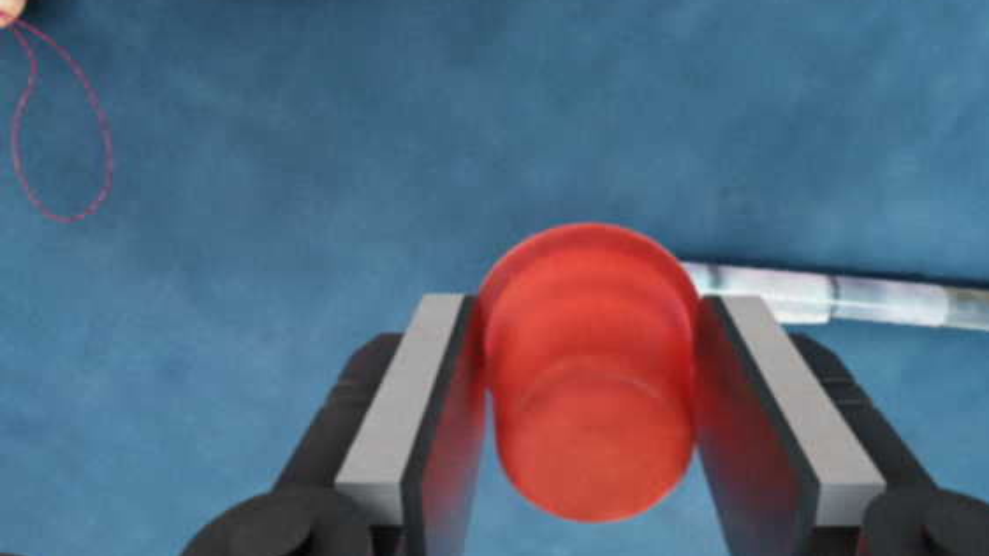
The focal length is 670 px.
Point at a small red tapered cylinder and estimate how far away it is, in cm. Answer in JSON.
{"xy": [597, 440], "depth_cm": 7.2}
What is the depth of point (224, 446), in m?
0.185
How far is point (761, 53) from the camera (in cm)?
14.7
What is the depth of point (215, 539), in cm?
4.5
